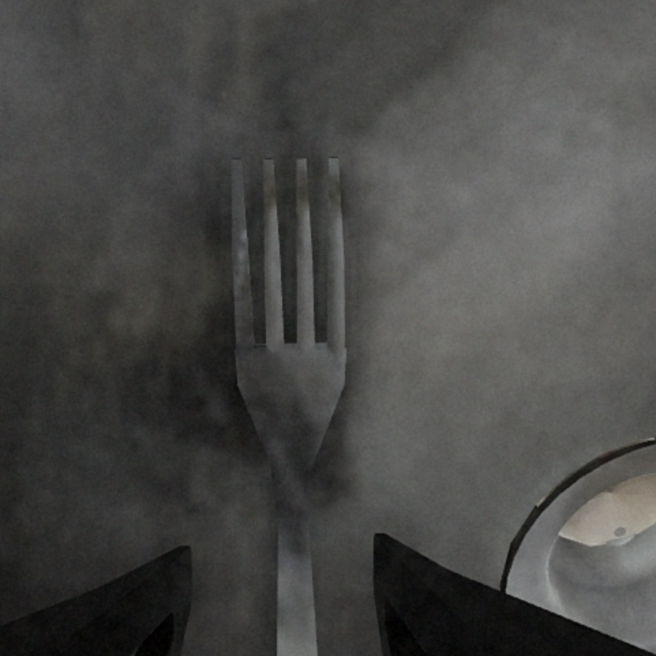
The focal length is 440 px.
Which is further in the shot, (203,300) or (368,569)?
(368,569)

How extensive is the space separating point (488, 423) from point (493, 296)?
1.35 inches

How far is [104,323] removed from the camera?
3.88 inches

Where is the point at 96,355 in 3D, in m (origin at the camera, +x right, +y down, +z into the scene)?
(-0.054, 0.006, 0.101)

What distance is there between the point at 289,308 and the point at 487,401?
0.056 m

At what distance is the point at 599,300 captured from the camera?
110 mm

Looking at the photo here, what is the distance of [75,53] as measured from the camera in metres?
0.082

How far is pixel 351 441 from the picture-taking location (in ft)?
0.380

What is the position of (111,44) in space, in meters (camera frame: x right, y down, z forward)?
(-0.042, -0.055, 0.082)

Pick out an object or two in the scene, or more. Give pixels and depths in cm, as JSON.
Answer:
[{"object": "steel fork", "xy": [297, 394], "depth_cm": 9.8}]

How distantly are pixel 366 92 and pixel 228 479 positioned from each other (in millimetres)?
97

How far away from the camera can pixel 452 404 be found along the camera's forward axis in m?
0.116

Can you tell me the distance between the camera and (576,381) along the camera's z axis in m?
0.117

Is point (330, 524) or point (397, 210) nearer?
point (397, 210)

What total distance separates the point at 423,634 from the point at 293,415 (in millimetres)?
45

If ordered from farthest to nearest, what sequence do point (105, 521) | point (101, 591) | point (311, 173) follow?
point (105, 521)
point (311, 173)
point (101, 591)

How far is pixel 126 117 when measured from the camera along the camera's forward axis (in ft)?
0.283

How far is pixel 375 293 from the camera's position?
0.104m
